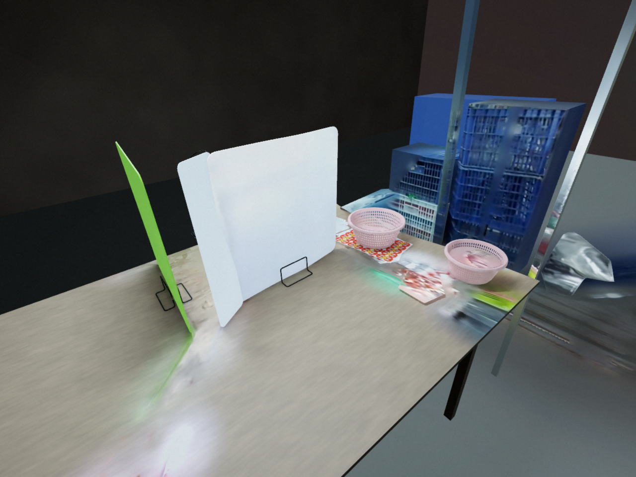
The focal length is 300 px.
The 3D distance between the white board partition at (x=269, y=197) and the pink plastic basket at (x=371, y=234) comes to 0.59 m.
distance from the green board partition at (x=140, y=186) to the red sticker sheets at (x=345, y=239) is roughly 1.09 m
The pink plastic basket at (x=371, y=234) appears at a camera distance of 1.54 m.
